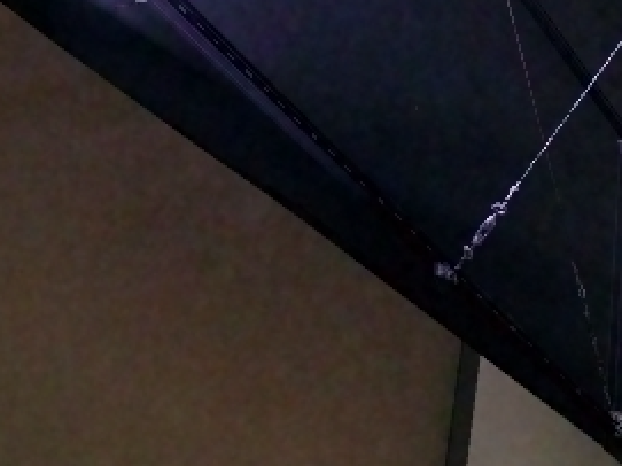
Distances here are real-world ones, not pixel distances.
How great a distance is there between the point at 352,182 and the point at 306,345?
46.29 inches

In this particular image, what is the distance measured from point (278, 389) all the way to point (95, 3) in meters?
1.361

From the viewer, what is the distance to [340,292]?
90.52 inches

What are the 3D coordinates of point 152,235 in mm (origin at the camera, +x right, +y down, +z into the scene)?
(-311, 4, 1850)

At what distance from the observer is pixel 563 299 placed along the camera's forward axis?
1.530m

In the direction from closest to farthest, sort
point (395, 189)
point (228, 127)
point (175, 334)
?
point (228, 127) → point (395, 189) → point (175, 334)

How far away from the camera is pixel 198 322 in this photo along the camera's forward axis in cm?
191.9

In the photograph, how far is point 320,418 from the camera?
2.182 meters

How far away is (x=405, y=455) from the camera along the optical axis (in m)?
2.430

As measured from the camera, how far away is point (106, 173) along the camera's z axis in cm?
177.9

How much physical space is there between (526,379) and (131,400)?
76.2cm

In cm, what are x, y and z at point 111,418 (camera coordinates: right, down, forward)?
(-36.1, 33.6, 172.7)

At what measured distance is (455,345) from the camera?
2.693m

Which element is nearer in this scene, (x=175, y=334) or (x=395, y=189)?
(x=395, y=189)

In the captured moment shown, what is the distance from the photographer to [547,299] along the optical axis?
1482mm

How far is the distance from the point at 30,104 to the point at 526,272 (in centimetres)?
91.2

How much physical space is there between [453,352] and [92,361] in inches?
49.75

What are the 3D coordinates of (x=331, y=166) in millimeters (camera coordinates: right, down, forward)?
(23, -74, 1033)

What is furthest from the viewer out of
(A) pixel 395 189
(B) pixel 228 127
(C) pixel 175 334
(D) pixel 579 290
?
(C) pixel 175 334

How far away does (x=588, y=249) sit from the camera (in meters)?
1.641

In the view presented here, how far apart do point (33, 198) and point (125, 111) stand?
11.08 inches

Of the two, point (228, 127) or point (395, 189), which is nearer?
point (228, 127)
